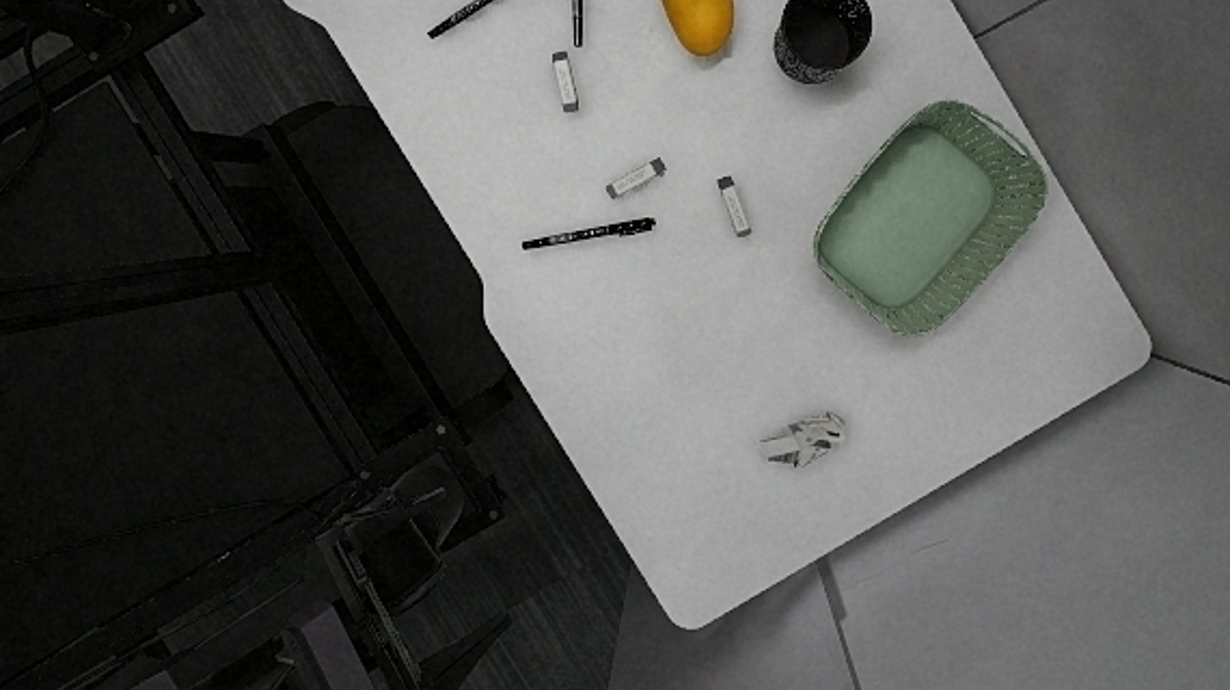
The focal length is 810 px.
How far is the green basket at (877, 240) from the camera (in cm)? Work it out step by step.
Real size ≈ 17.1 cm
Edge pixels: (869, 161), (994, 270)
Apparent size = √((994 - 869)² + (270 - 161)²) = 166 px
Depth = focal length · real size / apparent size = 810 · 17.1 / 166 = 83.4 cm
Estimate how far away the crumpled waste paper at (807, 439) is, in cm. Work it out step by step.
Real size ≈ 8.7 cm
Edge pixels: (768, 459), (843, 422)
Apparent size = √((843 - 768)² + (459 - 422)²) = 84 px
Depth = focal length · real size / apparent size = 810 · 8.7 / 84 = 83.9 cm
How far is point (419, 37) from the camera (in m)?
0.85
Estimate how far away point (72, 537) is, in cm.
88.6
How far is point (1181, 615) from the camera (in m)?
0.54
